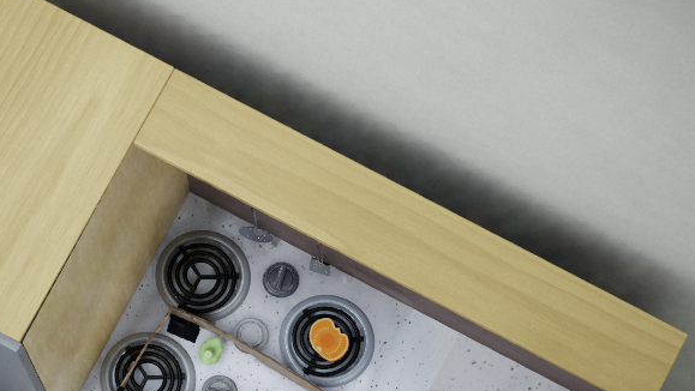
how far the cardboard fence at pixel x=283, y=368 from the hanging metal strainer at pixel x=257, y=238
A rough figure will do. -> 0.2 metres
Could you work out the distance between the surface at x=517, y=265 and the orange toy fruit at pixel x=328, y=349? A rough figure will do. -> 0.7 metres
What's the distance from my viewpoint to the hanging metal strainer at pixel x=257, y=238? A rough figure will do. -> 4.5 metres
depth of the knob at pixel x=276, y=286
A rough figure will do. -> 4.5 metres
